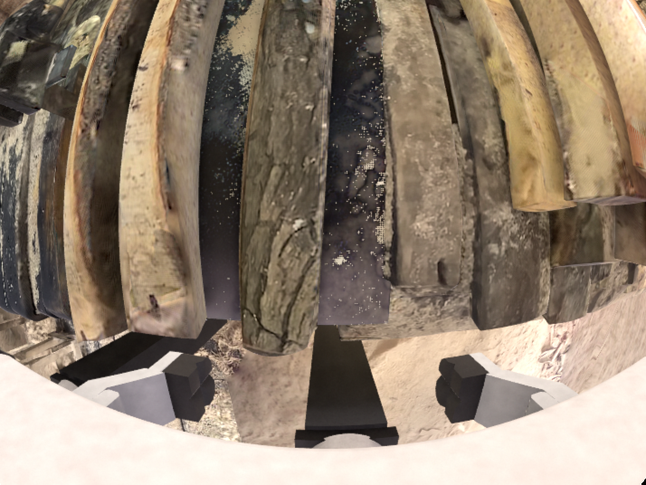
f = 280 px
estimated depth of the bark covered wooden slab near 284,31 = 324 mm
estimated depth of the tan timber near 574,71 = 223 mm
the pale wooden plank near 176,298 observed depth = 273 mm
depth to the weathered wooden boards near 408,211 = 369 mm
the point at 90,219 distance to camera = 298 mm
